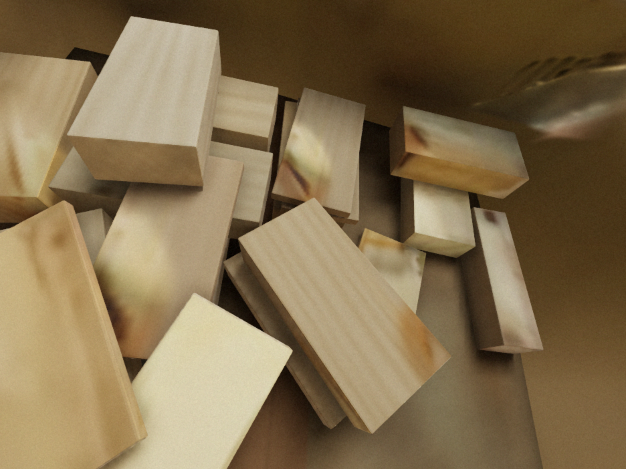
Depth-wise, of point (x=70, y=96) and the wooden block seen at (x=388, y=354), the nearer is the wooden block seen at (x=388, y=354).
The camera's distance to point (x=576, y=20) is greater than its distance to point (x=192, y=420) by three inches.
Between the wooden block seen at (x=388, y=354) and point (x=576, y=20), the distance is eight inches.
Point (x=482, y=53) and point (x=492, y=321) sit about seven inches from each other.
The estimated depth of point (x=492, y=321) from the camera is seven inches.
